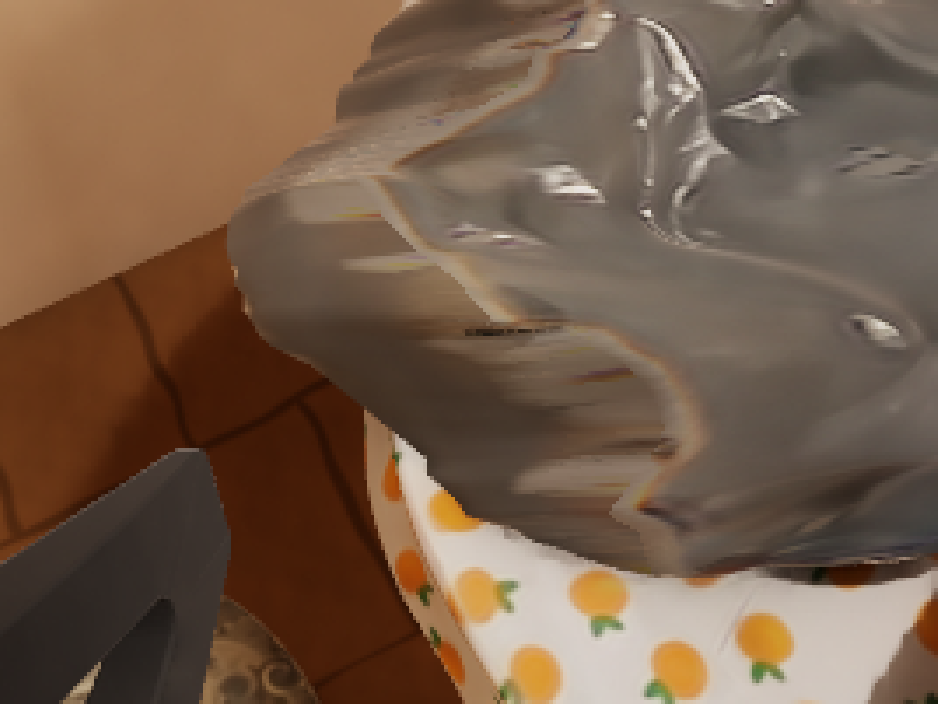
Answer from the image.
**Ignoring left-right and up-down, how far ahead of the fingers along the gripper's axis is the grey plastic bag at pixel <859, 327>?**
17.0 centimeters along the approach axis.

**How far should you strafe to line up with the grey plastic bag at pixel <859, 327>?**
For the grey plastic bag at pixel <859, 327>: 6.3 centimeters right.

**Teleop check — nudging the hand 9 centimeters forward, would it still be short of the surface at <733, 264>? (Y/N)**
Y

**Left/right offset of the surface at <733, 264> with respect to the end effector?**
Probably 3.1 centimeters right.

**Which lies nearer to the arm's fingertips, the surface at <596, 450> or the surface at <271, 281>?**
That's the surface at <596, 450>.

